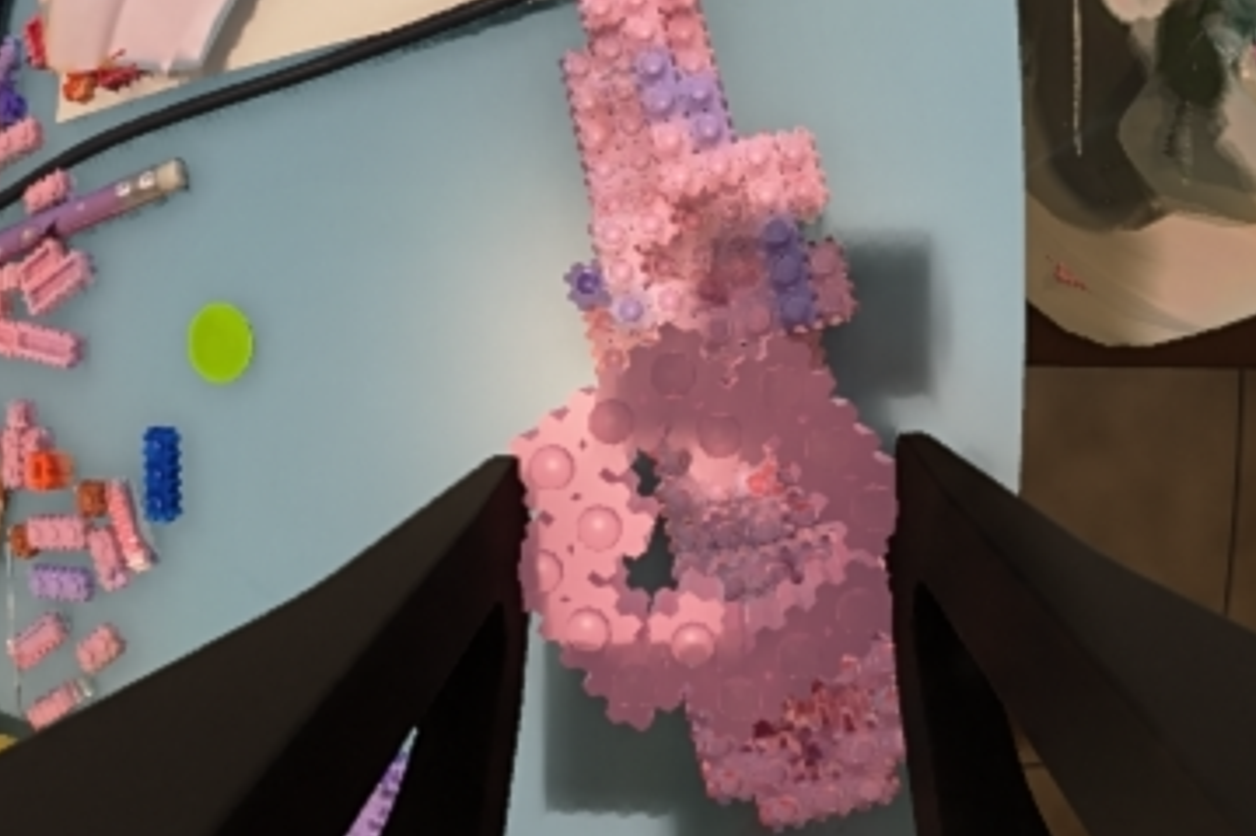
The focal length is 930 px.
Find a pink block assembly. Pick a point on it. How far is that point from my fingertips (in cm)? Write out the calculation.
Where the fingertips would meet: at (707, 496), depth ~ 9.1 cm
Pink block assembly: at (729, 428), depth ~ 8.6 cm
Ahead = object depth - fingertip depth = 8.6 - 9.1 = -0.5 cm
Right of the fingertips ~ 0.2 cm
Down from the fingertips ~ -0.8 cm
Straight-line distance = sqrt(ahead**2 + right**2 + down**2) = sqrt((-0.5)**2 + 0.2**2 + (-0.8)**2) = 1.0 cm
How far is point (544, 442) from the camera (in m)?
0.088
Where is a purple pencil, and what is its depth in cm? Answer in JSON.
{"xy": [106, 208], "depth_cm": 20.1}
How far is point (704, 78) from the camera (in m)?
0.170
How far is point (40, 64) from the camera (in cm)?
20.5
